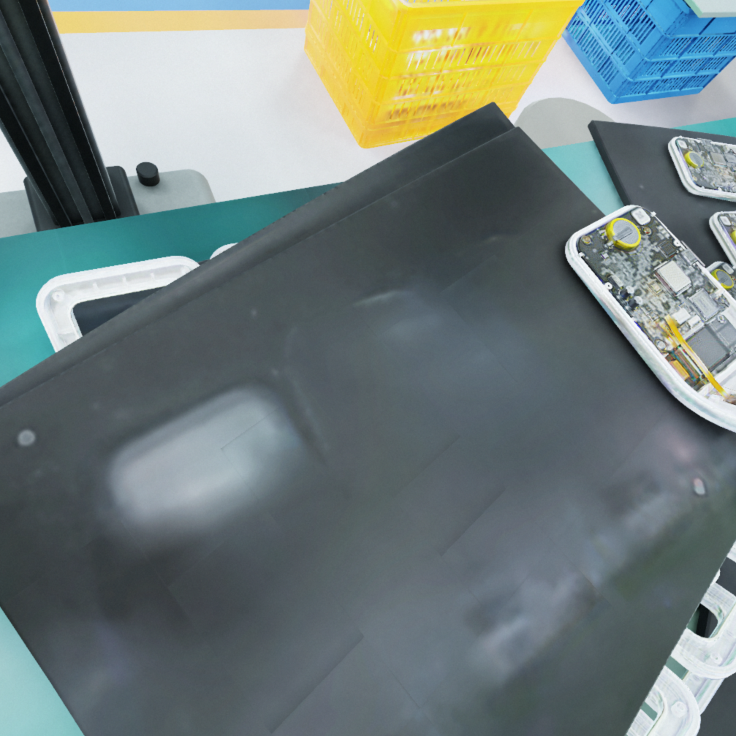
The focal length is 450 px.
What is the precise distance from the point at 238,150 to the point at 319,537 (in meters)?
1.292

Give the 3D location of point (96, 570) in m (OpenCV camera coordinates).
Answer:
(-0.099, 0.074, 0.166)

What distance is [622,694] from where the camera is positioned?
0.597 ft

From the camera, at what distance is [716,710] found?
27.5 centimetres

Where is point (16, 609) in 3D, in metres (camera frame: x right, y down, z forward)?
(-0.122, 0.084, 0.158)

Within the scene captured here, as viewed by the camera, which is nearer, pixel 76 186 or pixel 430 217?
pixel 430 217

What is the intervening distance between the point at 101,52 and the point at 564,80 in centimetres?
161.2

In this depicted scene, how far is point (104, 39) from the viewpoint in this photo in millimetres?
1261

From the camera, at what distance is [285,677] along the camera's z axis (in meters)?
0.167

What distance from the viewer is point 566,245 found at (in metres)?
0.261

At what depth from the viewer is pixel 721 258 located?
433mm

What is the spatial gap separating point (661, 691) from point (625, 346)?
0.162 metres

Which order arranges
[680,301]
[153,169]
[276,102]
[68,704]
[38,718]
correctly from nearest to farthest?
[68,704] → [38,718] → [680,301] → [153,169] → [276,102]

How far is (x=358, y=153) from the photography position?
4.443ft

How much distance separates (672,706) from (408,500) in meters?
0.145

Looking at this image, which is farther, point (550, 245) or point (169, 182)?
point (169, 182)

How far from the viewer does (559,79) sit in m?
1.768
